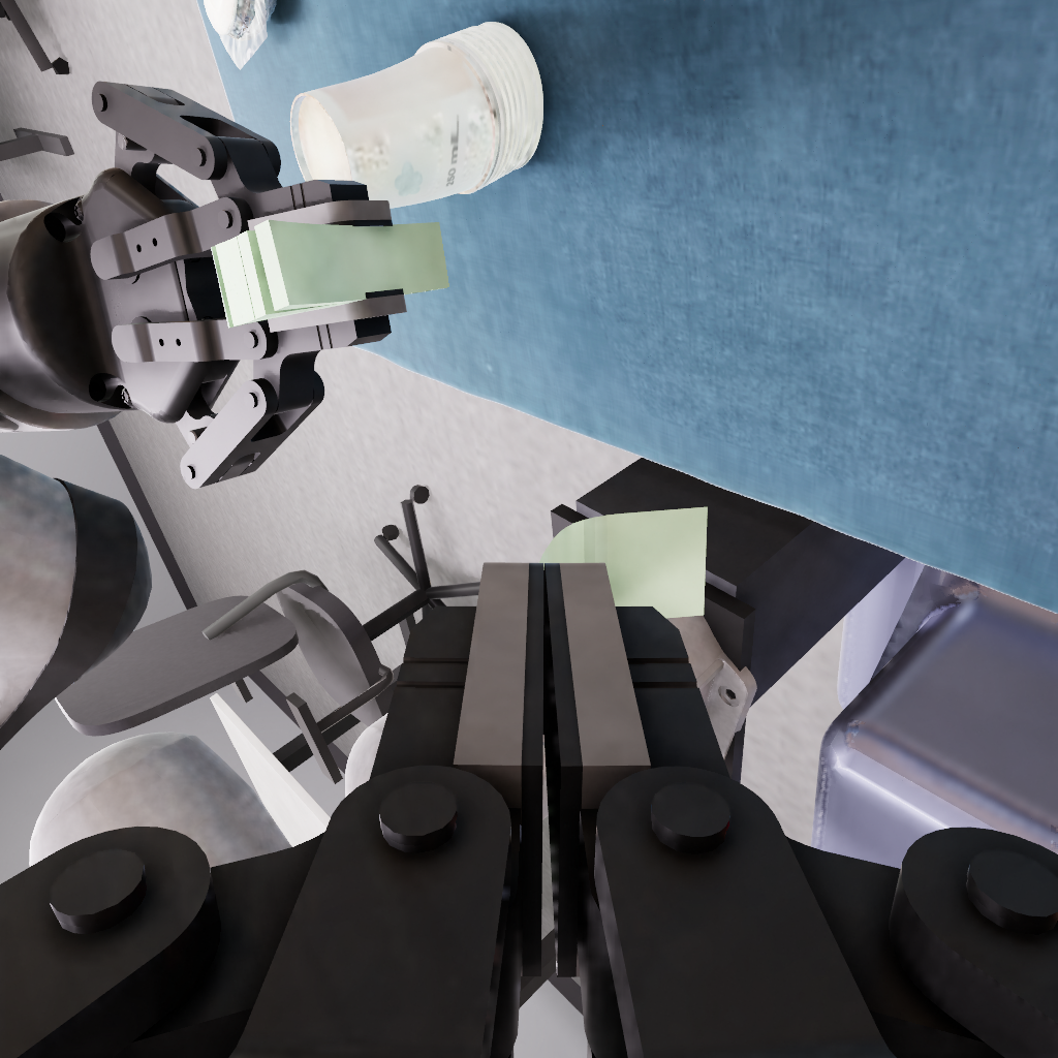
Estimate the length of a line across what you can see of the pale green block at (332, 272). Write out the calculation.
Real span ≈ 2.0 cm
Endpoints: (323, 224), (338, 305)
Apparent span = √((338 − 323)² + (305 − 224)²) = 82 px
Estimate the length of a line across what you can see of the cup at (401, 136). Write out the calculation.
Real span ≈ 10.3 cm
Endpoints: (303, 176), (493, 100)
Apparent span = √((493 − 303)² + (176 − 100)²) = 205 px
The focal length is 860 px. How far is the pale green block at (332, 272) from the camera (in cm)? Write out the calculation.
Depth = focal length × real span ÷ apparent span = 860 × 2.0 ÷ 82 = 21.0 cm
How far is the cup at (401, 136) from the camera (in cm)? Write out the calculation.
Depth = focal length × real span ÷ apparent span = 860 × 10.3 ÷ 205 = 43.2 cm
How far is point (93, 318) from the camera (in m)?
0.30
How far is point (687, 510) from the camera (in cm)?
12.9
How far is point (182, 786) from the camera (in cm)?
43.4
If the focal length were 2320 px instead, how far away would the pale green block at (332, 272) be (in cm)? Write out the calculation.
Depth = focal length × real span ÷ apparent span = 2320 × 2.0 ÷ 82 = 56.6 cm
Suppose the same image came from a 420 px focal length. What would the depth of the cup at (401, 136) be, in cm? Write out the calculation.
Depth = focal length × real span ÷ apparent span = 420 × 10.3 ÷ 205 = 21.1 cm
